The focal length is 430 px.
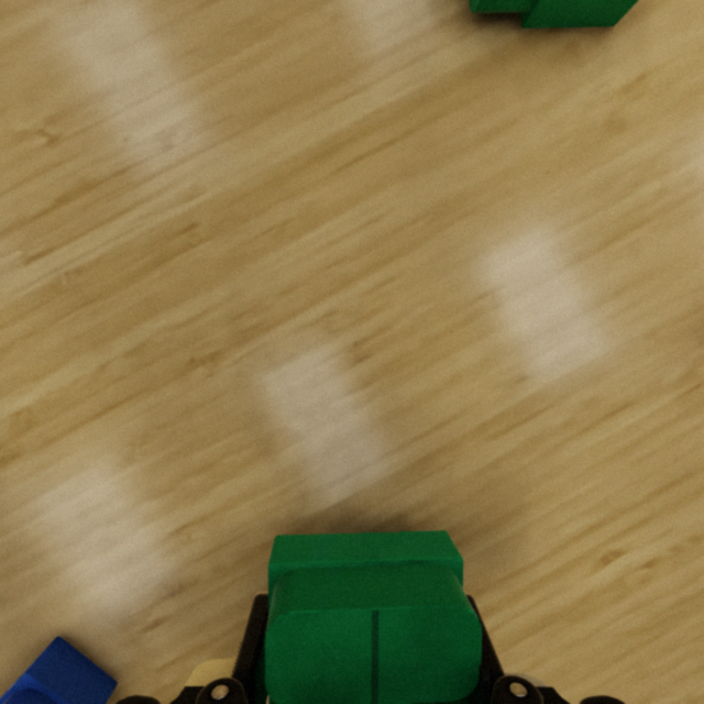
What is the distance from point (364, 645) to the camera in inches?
4.55

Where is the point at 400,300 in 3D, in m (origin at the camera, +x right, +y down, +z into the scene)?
(0.020, -0.021, 0.172)

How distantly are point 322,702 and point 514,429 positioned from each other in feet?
0.379

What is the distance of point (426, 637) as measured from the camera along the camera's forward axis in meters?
0.117

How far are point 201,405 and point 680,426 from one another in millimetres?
200

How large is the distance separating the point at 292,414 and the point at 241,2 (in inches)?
6.24

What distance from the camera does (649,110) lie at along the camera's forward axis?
0.568ft

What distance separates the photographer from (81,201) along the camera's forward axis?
16.2 centimetres

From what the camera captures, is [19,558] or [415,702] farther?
[19,558]

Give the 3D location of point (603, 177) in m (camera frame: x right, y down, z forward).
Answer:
(0.102, -0.071, 0.174)

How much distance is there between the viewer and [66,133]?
0.527 feet

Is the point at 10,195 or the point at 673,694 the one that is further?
the point at 673,694

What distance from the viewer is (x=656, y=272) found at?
177 mm

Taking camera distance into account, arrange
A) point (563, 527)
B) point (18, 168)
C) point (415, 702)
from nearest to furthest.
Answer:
point (415, 702), point (18, 168), point (563, 527)

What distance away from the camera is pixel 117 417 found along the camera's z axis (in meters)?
0.168

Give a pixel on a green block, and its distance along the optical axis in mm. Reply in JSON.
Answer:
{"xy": [343, 589], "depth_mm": 124}

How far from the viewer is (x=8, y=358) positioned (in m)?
0.164

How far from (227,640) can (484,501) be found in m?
0.120
